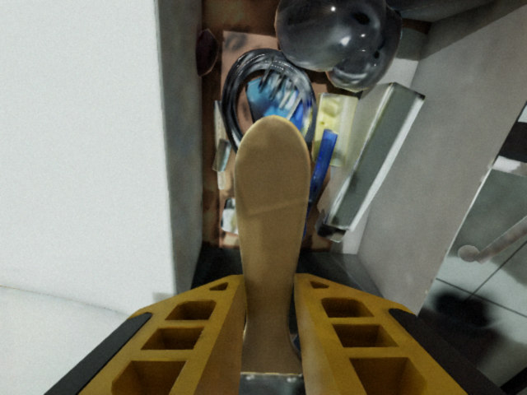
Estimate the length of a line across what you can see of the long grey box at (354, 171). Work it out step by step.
Real size ~ 14.1 cm
Edges: (322, 236), (399, 83)
Size in pixels = sqrt((399 - 322)**2 + (236 - 83)**2) = 171 px
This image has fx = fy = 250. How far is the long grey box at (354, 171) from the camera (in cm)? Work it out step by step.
Distance = focal length * real size / size in pixels = 250 * 14.1 / 171 = 20.6 cm
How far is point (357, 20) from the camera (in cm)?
14.9
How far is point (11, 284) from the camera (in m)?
0.200
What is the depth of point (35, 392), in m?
0.146
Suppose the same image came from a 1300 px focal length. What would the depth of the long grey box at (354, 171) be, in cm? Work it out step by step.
Distance = focal length * real size / size in pixels = 1300 * 14.1 / 171 = 107.2 cm
